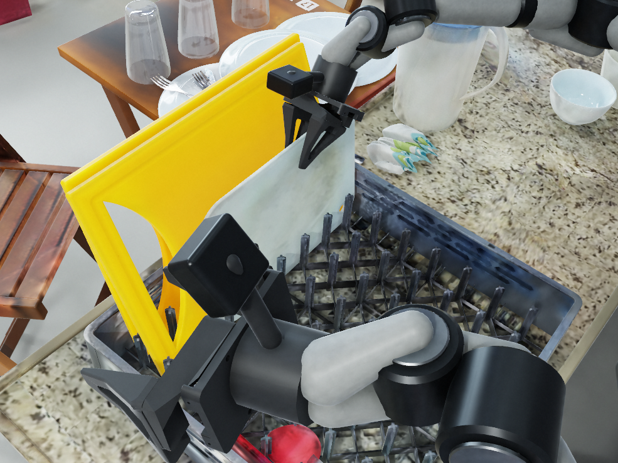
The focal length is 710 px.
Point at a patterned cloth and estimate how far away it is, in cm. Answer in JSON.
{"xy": [413, 148], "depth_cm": 126.0}
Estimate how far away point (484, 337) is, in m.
0.424
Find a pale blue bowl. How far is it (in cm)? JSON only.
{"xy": [588, 96], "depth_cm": 143.9}
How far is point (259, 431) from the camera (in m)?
0.909
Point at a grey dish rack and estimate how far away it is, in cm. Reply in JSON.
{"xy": [386, 207], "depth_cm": 115.0}
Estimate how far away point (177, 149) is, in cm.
87.6
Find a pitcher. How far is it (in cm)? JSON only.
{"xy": [420, 87], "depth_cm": 127.3}
